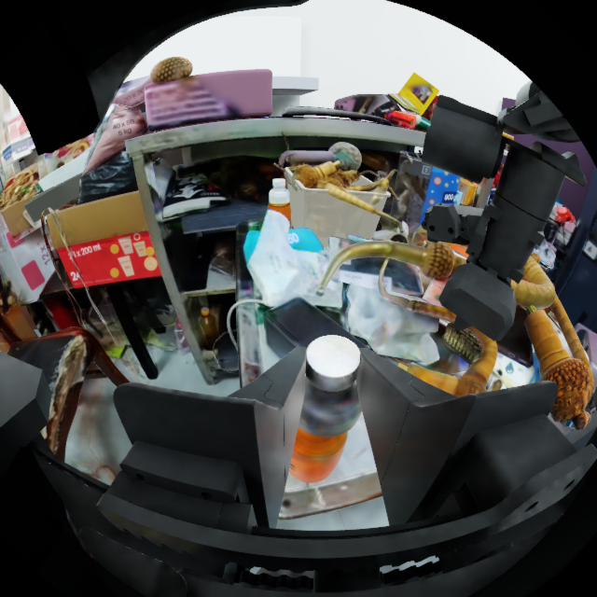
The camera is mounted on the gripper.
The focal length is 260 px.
> Seen from the camera, which is farther off, the spot at <197, 328> or the large yellow brown pipe @ <437, 266>?
My answer is the spot at <197, 328>.
> For this image, determine the depth of the spot at <254, 224>.
Somewhere near 0.512m.
> What distance is there between the orange brown pipe @ <576, 391> and the large yellow brown pipe @ <437, 266>?
roughly 0.243m
> What's the camera's distance to the orange brown pipe @ <576, 391>?
Its depth is about 0.155m.
